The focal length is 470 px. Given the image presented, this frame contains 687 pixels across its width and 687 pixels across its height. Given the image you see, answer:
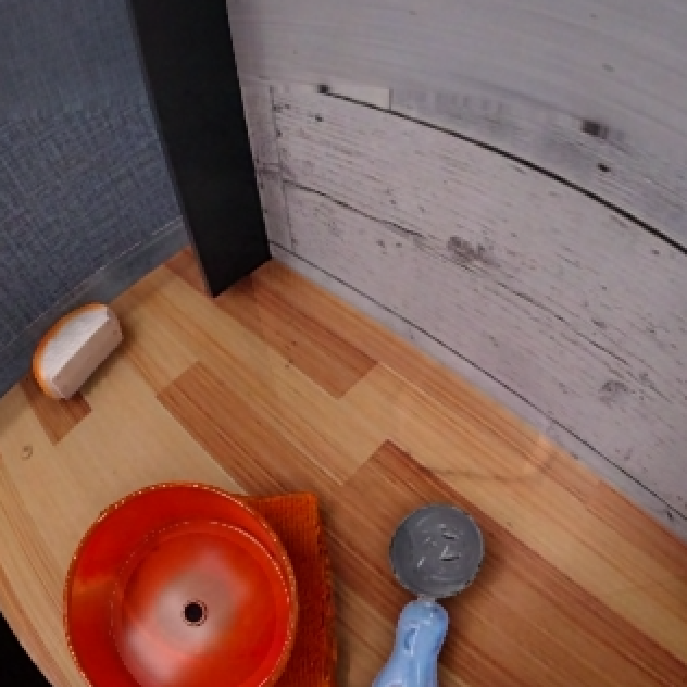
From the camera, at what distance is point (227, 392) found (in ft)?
0.747

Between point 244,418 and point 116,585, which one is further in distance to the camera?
point 244,418

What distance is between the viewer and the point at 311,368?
234 mm

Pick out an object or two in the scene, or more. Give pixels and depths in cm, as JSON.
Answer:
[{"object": "red container", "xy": [220, 611], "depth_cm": 15.1}, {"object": "scoop", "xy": [435, 535], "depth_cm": 17.2}]

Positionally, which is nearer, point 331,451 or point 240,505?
point 240,505

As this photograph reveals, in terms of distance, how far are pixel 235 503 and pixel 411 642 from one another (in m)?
0.078

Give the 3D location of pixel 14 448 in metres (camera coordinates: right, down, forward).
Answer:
(-0.187, 0.050, 0.215)

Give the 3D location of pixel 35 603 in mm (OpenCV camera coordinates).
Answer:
(-147, 112, 161)

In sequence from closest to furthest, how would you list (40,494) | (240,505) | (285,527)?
(240,505) < (285,527) < (40,494)

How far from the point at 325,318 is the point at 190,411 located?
87 millimetres

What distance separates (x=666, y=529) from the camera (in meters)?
0.166

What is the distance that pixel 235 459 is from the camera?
20.4cm

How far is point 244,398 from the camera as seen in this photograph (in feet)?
0.736

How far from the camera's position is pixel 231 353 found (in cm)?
24.3

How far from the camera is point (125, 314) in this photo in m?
0.271

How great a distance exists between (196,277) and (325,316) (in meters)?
0.092

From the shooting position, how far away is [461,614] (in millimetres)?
154

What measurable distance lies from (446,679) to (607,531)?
3.75 inches
